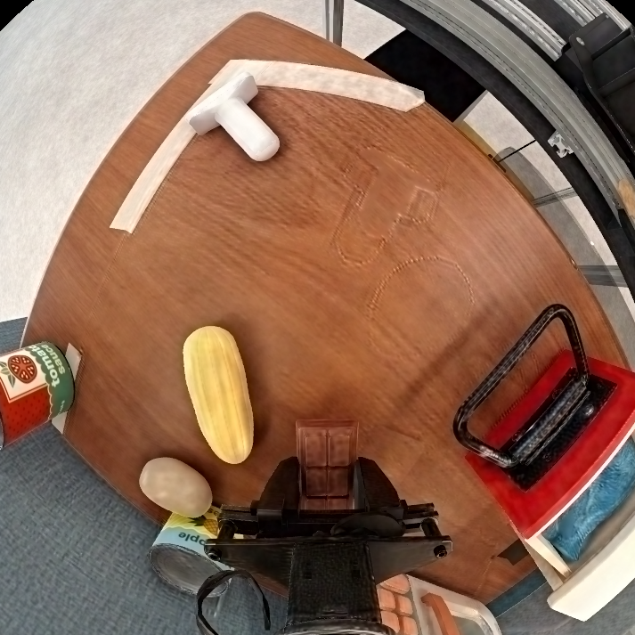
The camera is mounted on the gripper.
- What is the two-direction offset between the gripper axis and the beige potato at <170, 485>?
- left 104 mm, down 23 mm
